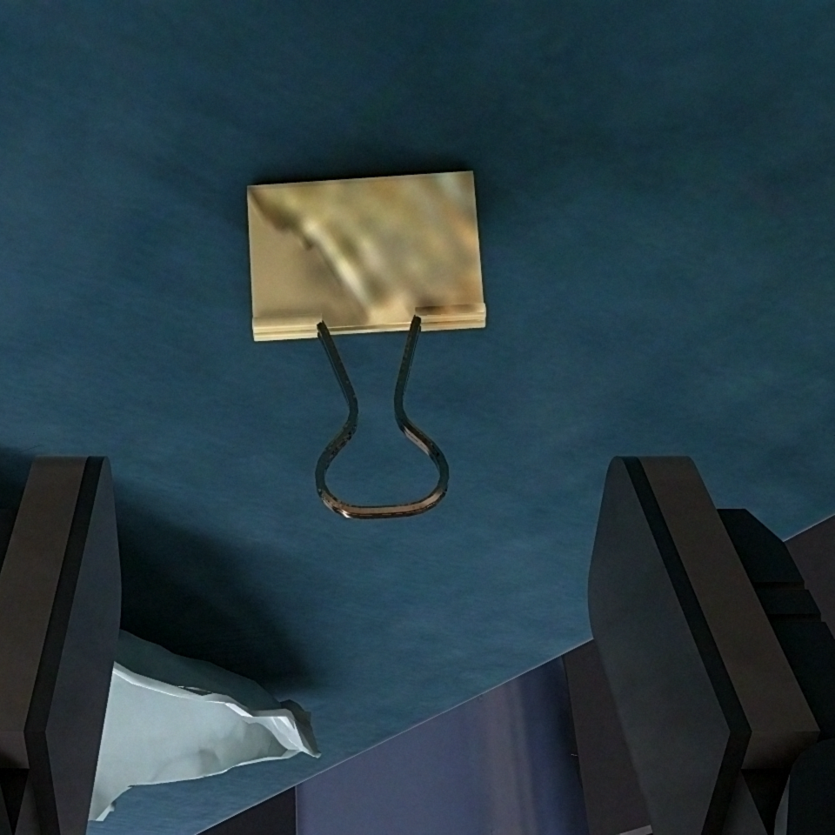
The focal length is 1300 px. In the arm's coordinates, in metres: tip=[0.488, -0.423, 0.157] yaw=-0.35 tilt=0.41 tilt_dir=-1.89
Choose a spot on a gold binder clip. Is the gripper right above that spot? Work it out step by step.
Gold binder clip: at (359, 259)
Spot straight below the gripper: (333, 54)
Gap right in the image ~ 0.005 m
Gap up in the image ~ -0.025 m
Image right, in the arm's axes = (cos(yaw), sin(yaw)) = (cos(-0.35), sin(-0.35)) = (0.939, -0.343)
Image up, in the arm's axes = (-sin(yaw), cos(yaw)) = (0.343, 0.939)
Move = gap right * image right + gap up * image up = 0.005 * (0.939, -0.343) + (-0.025) * (0.343, 0.939) = (-0.004, -0.025) m
New position = tip + move = (0.488, -0.423) + (-0.004, -0.025) = (0.484, -0.448) m
Distance to move = sqrt((-0.004)**2 + (-0.025)**2) = 0.025 m
Lined up (within 0.02 m)? 0.025 >= 0.02, so no
